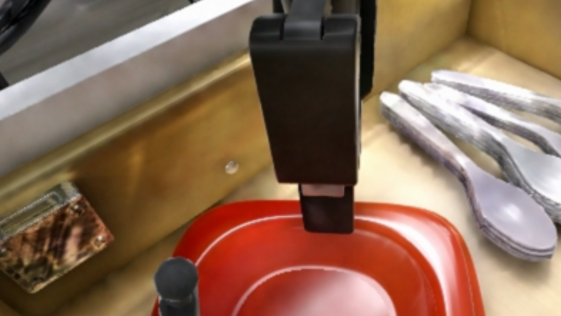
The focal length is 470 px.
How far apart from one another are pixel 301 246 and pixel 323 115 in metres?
0.132

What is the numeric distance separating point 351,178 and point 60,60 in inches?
69.54

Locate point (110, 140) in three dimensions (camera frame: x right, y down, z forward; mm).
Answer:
(-75, -7, 222)

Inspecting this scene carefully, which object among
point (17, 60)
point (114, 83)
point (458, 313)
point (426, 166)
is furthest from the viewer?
point (17, 60)

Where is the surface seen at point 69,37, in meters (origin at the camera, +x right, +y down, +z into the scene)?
(-0.738, -0.422, 1.806)

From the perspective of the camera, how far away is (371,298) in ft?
0.752

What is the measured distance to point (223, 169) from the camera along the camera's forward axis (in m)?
0.279

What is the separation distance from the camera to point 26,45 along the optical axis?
1803 mm

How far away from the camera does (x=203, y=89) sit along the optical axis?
239 mm

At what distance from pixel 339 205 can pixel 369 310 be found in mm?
67

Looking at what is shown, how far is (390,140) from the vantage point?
30.6 centimetres

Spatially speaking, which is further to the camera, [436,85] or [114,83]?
[436,85]

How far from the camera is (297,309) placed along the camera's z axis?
0.759 ft

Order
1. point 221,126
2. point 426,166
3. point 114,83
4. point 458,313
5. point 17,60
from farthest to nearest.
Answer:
point 17,60, point 426,166, point 221,126, point 114,83, point 458,313

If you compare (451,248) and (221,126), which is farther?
(221,126)

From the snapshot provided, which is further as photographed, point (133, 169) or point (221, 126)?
point (221, 126)

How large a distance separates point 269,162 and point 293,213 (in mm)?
58

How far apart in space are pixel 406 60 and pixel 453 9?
0.054 meters

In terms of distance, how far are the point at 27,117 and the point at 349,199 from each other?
0.444ft

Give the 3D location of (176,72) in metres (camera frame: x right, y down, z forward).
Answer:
(-0.050, -0.041, 0.240)

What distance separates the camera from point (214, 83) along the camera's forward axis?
242 millimetres

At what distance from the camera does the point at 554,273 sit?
22.8cm

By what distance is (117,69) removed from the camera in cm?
22.1
